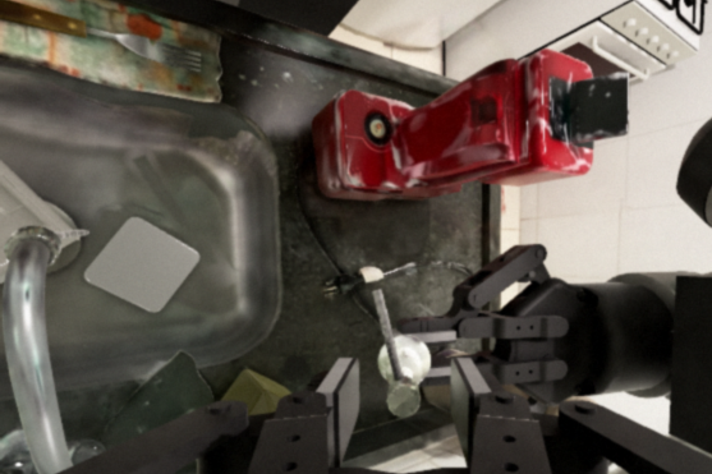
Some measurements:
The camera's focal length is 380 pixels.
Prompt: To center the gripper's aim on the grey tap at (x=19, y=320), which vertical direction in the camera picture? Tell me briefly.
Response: Nudge it up.

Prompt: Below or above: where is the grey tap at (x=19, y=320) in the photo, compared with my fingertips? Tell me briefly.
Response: The grey tap at (x=19, y=320) appears above the fingertips in the photo.

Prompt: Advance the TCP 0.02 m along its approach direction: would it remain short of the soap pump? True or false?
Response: true

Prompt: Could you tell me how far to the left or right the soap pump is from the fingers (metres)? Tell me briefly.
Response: Something like 0.002 m to the left.

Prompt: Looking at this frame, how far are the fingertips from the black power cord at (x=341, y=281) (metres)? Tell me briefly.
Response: I'd put it at 0.408 m.

